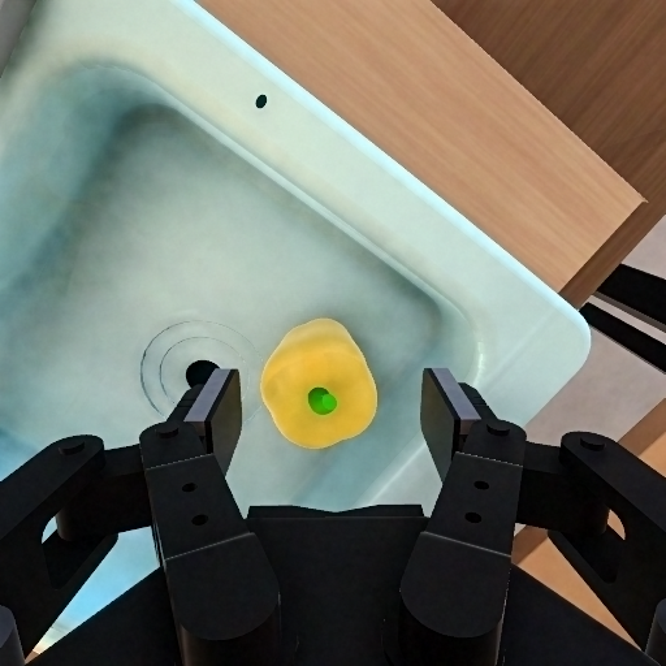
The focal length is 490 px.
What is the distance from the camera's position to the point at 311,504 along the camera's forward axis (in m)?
0.238

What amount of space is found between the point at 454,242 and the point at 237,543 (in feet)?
0.399

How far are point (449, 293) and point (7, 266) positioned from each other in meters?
0.168

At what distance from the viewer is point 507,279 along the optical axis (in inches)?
6.46

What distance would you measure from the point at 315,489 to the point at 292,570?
17.7 cm

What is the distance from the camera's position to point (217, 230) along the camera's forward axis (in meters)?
0.211

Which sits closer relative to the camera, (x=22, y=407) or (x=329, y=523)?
(x=329, y=523)

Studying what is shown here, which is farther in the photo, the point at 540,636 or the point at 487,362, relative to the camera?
the point at 487,362

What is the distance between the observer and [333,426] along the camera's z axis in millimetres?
184

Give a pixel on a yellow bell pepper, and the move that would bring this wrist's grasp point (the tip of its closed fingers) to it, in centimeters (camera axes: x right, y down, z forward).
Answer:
[333,381], offset (0.1, -0.3, 2.4)

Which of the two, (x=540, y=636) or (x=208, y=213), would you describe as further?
(x=208, y=213)

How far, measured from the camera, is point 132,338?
8.95 inches

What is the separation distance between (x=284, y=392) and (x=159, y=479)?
0.094m

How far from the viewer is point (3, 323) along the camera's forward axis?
212mm

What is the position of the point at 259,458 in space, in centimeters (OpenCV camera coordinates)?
(-3.7, 6.4, 25.0)

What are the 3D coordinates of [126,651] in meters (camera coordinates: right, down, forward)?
(-0.025, 0.039, 0.060)

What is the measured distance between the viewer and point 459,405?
125mm

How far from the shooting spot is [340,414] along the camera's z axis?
0.183 metres
